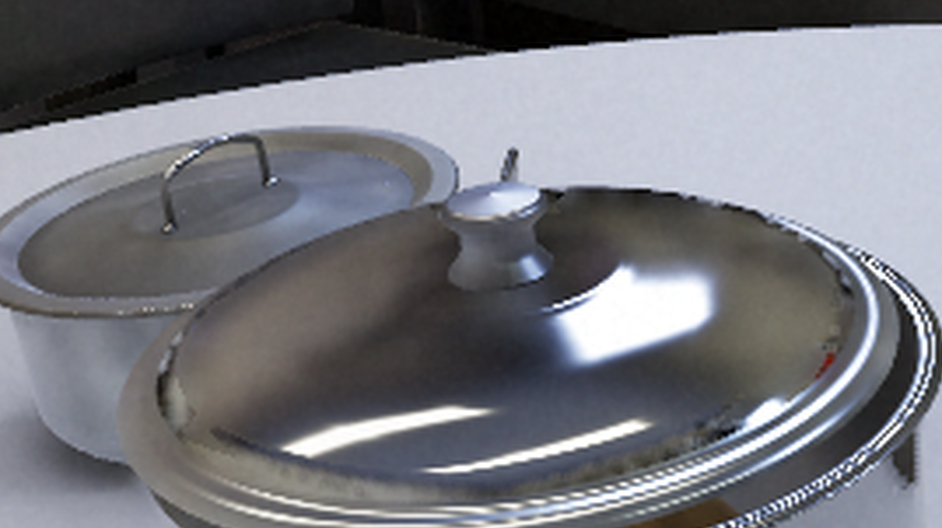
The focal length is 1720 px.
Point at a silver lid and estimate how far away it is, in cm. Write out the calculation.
Position in the image: (523, 365)
Opposite edges: (119, 442), (885, 289)
Size in the image = √((885 - 119)² + (442 - 289)²) = 781 px
Physical size ≈ 9.1 cm
Distance from the camera = focal length · physical size / size in the image = 1720 · 9.1 / 781 = 20.0 cm
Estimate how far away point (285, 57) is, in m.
1.470
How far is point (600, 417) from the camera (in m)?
0.176
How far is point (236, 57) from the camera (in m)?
1.486
